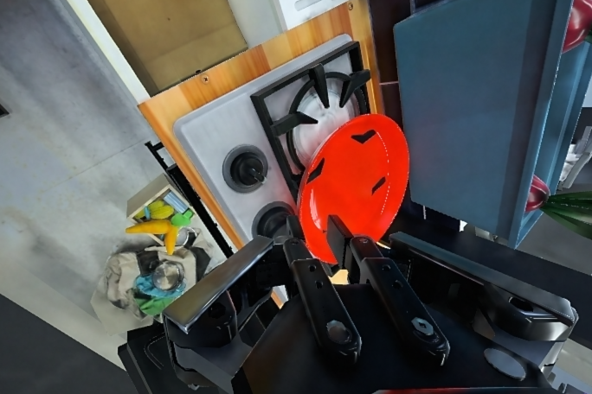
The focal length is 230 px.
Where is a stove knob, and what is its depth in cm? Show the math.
Pixel: (240, 169)
Edge pixels: (230, 173), (263, 165)
Apparent size = sqrt((263 - 230)**2 + (173 - 165)**2) = 34 px
Actual size ~ 3.3 cm
Depth = focal length * actual size / apparent size = 230 * 3.3 / 34 = 22.3 cm
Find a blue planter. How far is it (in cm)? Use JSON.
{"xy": [509, 73], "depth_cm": 17.6}
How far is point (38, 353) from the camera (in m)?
0.69
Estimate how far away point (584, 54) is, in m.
0.20
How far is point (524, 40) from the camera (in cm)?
16.1
